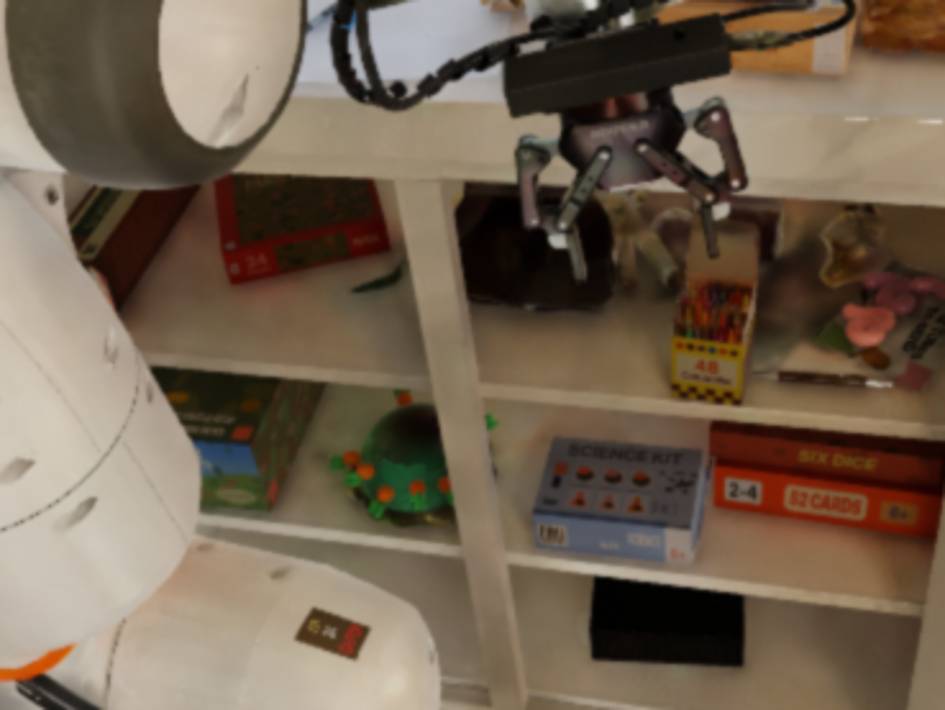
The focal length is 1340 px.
The camera sees the yellow crayon box near (715,301) at a depth of 1.3 meters.
The maximum extent of the blue box near (621,511) is roughly 0.2 meters.
The distance between the lens and the red game box near (895,503) is 1.6 meters.
